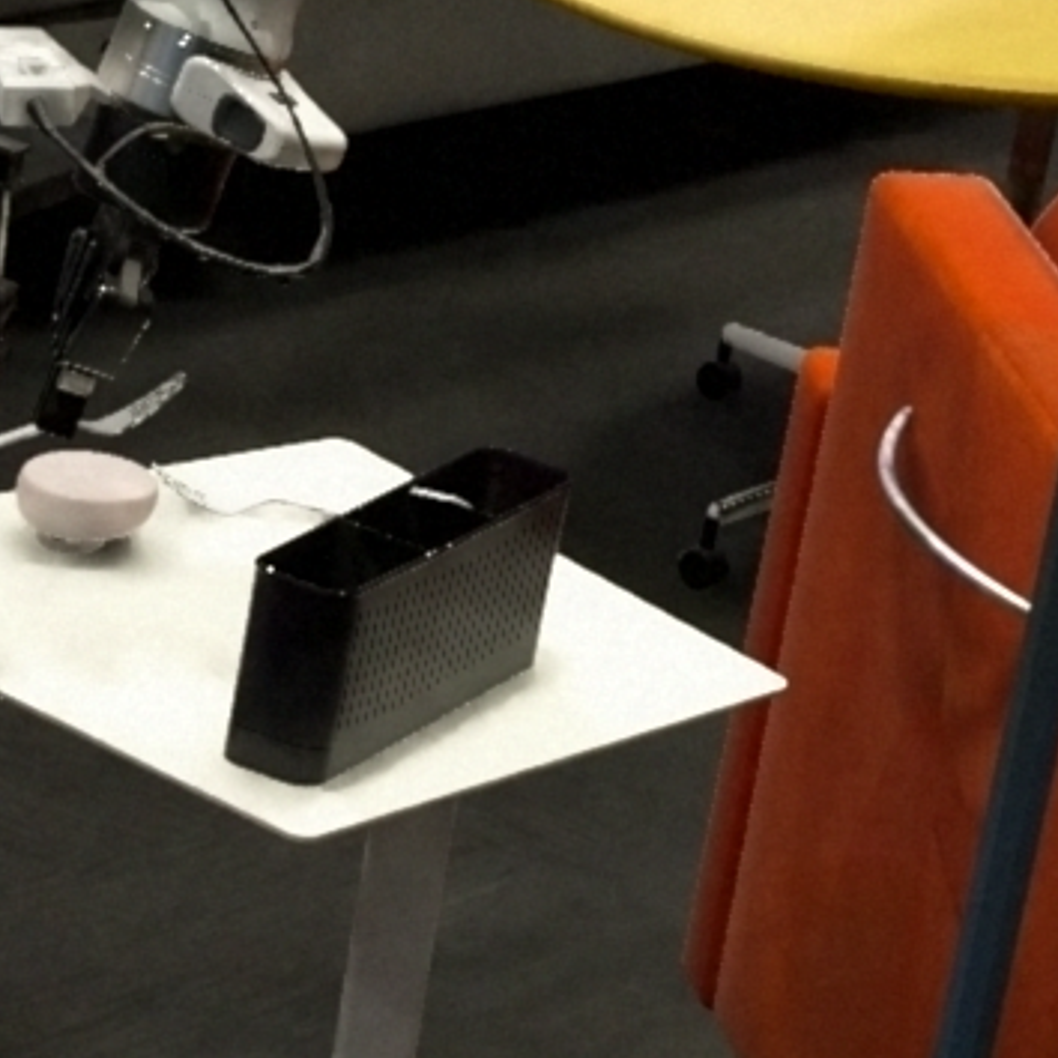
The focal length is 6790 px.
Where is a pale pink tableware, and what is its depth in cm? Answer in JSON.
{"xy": [103, 488], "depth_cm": 372.3}
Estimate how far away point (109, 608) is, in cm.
367.2
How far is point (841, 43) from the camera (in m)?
5.320
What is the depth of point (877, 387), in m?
4.276
